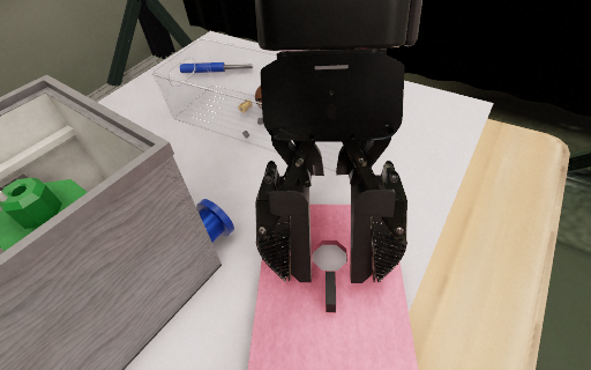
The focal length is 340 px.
Between the surface at (291, 35) and the surface at (21, 339), the one lying at greater depth is the surface at (21, 339).
From the lens, the surface at (379, 204) is about 23.1 centimeters away.
The Euclidean distance from the surface at (379, 204) to the surface at (23, 121) measures 27.0 centimeters.
The surface at (264, 249) and the surface at (21, 339) are 14.7 centimeters apart.
Between the surface at (116, 243) and the surface at (291, 35), the distance is 17.1 centimeters.
The surface at (264, 249) has a depth from the camera of 25.7 centimeters.
From where the picture was taken, the surface at (116, 243) is about 20.4 centimeters away.
